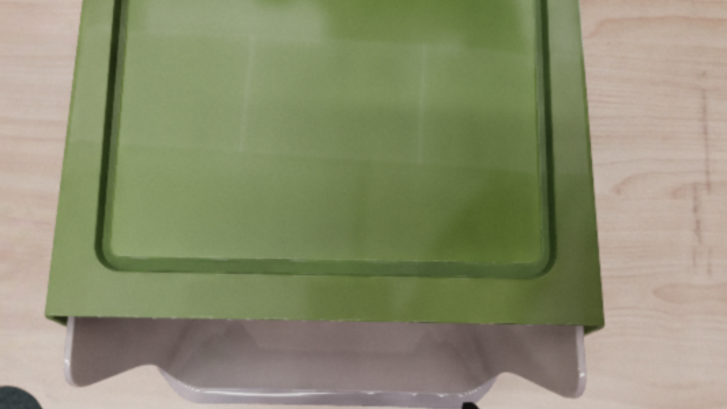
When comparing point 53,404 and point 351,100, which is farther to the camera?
point 53,404

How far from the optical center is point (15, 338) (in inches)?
8.08

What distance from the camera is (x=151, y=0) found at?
0.334ft

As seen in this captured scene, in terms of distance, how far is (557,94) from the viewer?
105 millimetres

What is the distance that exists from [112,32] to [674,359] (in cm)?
30.5

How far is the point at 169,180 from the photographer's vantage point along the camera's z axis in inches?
3.78

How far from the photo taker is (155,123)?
0.098 metres

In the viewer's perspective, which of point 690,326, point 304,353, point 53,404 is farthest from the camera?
point 690,326

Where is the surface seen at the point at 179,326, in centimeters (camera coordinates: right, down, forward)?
(-7.9, 5.2, 15.7)

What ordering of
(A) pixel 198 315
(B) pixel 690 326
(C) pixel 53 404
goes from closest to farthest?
(A) pixel 198 315, (C) pixel 53 404, (B) pixel 690 326

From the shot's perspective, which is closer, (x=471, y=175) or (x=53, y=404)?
(x=471, y=175)

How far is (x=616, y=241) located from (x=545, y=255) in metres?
0.164

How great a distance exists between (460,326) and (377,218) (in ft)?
0.350

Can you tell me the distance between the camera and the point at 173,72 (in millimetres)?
100

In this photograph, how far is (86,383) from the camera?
0.101 meters

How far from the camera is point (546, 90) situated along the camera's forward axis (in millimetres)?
107

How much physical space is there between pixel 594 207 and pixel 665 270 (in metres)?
0.177

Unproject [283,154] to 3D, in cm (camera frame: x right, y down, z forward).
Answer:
(-2.1, -1.3, 9.9)

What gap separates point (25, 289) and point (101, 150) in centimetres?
18.1

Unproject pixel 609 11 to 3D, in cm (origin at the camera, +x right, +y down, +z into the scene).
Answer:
(15.3, -12.1, 25.0)

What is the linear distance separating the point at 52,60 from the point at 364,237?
252mm

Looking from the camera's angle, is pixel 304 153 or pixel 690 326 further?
pixel 690 326

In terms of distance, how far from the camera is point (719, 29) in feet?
0.827
